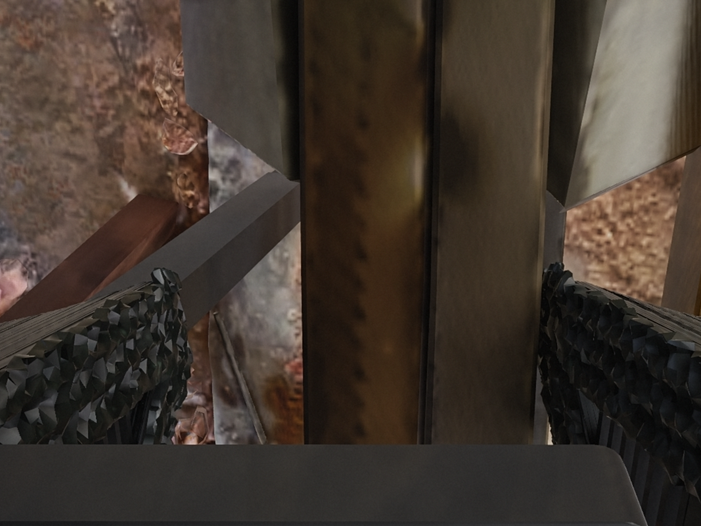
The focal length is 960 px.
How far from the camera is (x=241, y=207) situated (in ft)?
2.79

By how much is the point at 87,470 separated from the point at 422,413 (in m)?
0.09

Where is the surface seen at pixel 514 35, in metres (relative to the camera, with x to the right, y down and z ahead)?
(0.021, -0.029, 0.123)

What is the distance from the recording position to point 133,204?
106.6 cm

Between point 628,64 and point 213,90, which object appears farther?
point 213,90

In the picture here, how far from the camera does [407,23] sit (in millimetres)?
126

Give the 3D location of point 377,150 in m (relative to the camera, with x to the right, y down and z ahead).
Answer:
(0.004, -0.015, 0.133)

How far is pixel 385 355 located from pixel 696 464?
63 mm

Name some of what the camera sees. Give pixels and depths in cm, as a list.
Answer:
- thin grey-brown rod [248,400]: 110.4 cm

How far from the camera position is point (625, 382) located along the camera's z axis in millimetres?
107

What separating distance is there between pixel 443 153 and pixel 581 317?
2.8 centimetres

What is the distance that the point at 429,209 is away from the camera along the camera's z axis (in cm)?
13.6

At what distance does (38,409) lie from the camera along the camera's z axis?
0.285 feet

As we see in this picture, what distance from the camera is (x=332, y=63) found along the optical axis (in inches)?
5.07

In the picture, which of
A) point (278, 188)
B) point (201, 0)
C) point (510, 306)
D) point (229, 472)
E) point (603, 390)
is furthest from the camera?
point (278, 188)

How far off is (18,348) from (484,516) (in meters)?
0.05

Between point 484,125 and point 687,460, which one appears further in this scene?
point 484,125

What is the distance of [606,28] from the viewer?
4.80 inches
